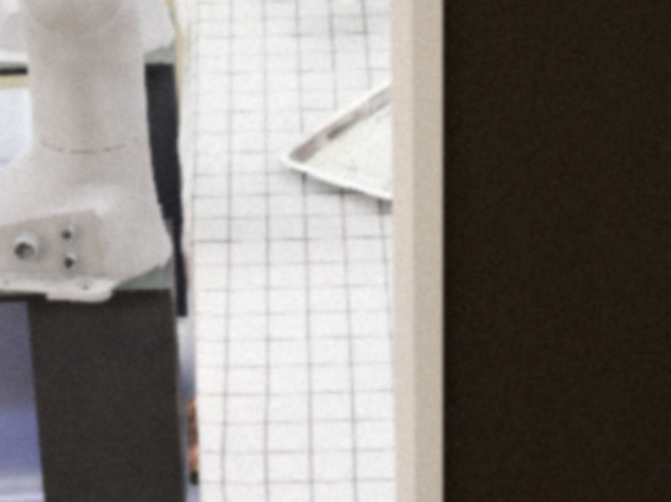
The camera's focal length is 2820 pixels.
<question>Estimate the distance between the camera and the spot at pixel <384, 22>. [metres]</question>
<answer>roughly 3.23 m</answer>
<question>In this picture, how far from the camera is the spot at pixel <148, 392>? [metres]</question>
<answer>roughly 2.78 m</answer>
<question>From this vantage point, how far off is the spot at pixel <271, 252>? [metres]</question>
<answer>roughly 2.77 m</answer>
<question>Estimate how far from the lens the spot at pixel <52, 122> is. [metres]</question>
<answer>roughly 2.65 m</answer>
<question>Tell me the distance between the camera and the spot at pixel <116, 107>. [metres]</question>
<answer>roughly 2.65 m</answer>
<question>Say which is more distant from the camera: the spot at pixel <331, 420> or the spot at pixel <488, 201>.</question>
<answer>the spot at pixel <331, 420></answer>
